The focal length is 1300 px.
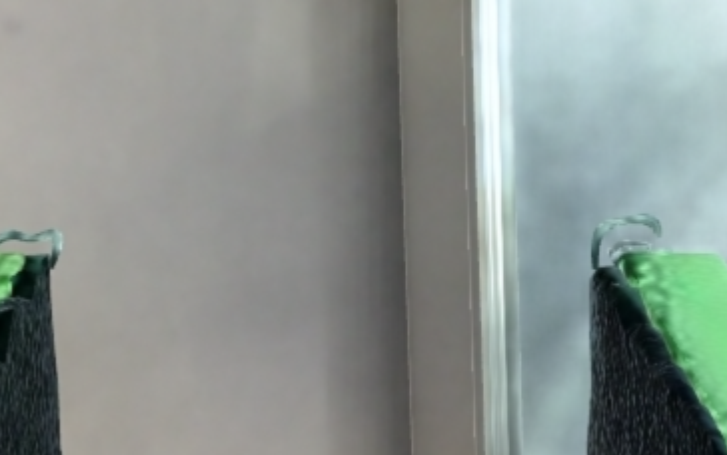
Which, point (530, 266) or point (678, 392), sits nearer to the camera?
point (678, 392)

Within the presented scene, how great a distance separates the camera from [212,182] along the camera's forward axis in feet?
0.612

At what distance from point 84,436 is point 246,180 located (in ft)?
0.143

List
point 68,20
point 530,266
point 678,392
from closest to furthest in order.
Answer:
point 678,392, point 68,20, point 530,266

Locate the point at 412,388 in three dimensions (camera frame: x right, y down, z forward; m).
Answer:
(0.007, 0.023, 0.190)

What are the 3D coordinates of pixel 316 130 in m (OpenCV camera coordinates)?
(-0.007, -0.014, 0.190)

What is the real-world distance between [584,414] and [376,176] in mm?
51

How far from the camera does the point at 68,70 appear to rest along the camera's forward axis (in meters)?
0.179

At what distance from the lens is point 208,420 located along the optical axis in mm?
191

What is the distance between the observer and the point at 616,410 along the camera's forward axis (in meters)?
0.085

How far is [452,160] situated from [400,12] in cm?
3.2

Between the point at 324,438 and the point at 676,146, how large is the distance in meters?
0.071

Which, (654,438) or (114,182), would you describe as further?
(114,182)

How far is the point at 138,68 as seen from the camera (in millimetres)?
181

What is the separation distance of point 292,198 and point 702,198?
2.60 inches

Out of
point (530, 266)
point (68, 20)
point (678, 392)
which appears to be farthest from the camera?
point (530, 266)

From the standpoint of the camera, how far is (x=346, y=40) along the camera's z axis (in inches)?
7.46

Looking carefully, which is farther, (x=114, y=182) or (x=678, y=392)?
(x=114, y=182)

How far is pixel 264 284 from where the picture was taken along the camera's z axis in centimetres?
19.1

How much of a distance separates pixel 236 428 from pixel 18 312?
116 mm

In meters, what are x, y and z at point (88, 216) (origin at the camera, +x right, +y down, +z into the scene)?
(-0.039, -0.002, 0.182)

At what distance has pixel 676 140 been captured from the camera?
20.5cm

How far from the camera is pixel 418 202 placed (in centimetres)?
17.9
